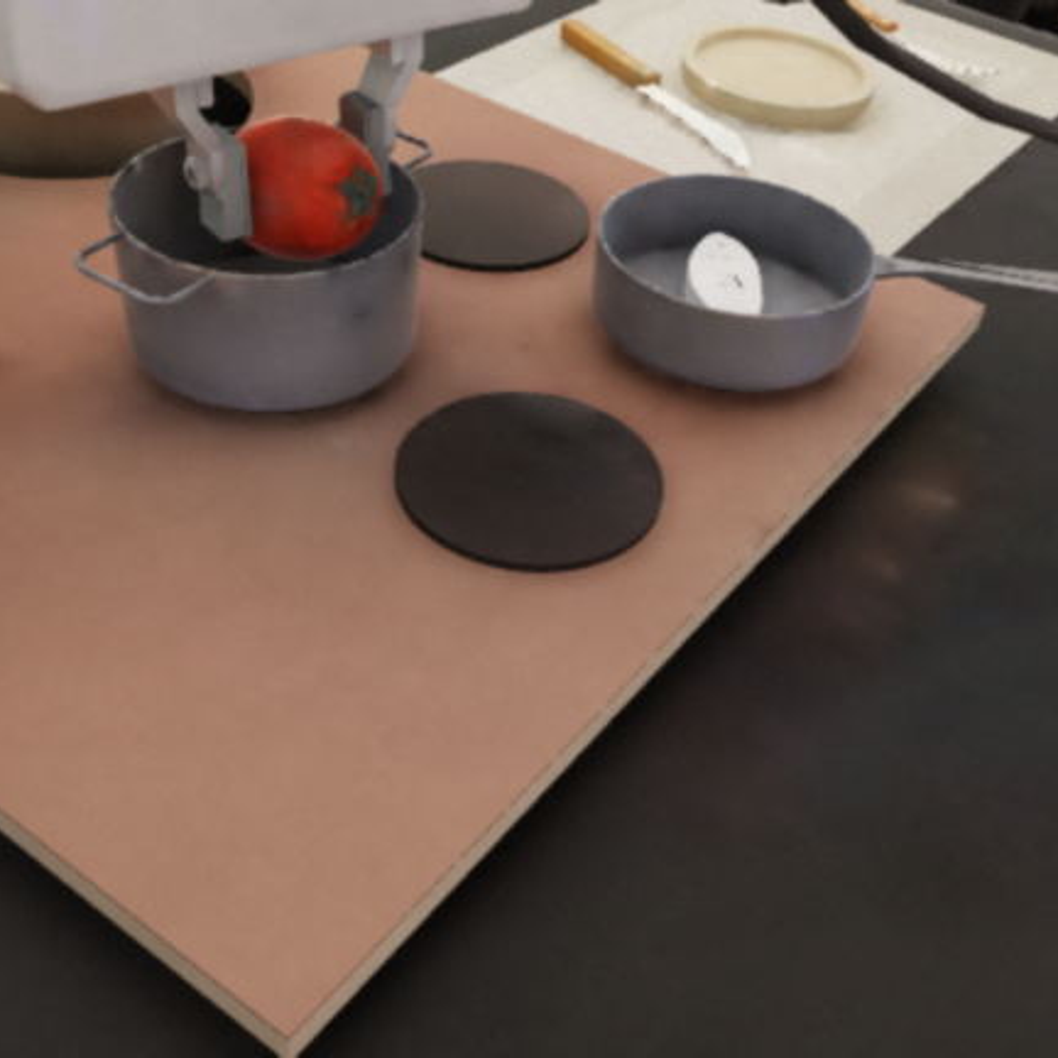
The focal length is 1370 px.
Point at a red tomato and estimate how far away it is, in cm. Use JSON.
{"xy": [322, 216], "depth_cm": 48.6}
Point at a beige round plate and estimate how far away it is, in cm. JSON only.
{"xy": [718, 60], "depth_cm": 89.5}
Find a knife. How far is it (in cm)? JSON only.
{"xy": [733, 150], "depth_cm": 80.7}
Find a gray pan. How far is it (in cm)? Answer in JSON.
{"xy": [664, 326], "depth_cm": 54.3}
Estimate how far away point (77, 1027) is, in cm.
37.7
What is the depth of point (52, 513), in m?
0.468
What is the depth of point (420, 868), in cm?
37.8
